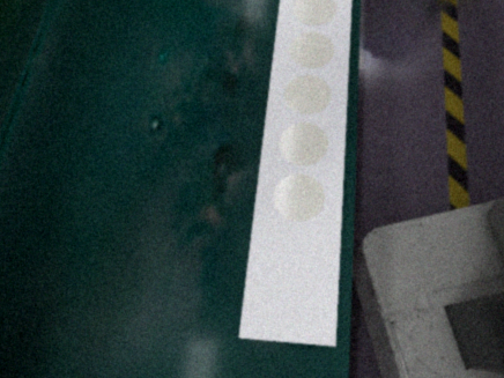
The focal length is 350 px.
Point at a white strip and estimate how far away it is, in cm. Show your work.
Position in the image: (313, 54)
Opposite edges: (288, 50), (334, 50)
Span in pixels = 334 − 288 = 46 px
Actual span ≈ 3.8 cm
Distance = focal length × actual span ÷ span in pixels = 350 × 3.8 ÷ 46 = 28.9 cm
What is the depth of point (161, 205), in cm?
26.5
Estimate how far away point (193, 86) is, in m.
0.295
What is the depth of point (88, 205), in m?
0.266
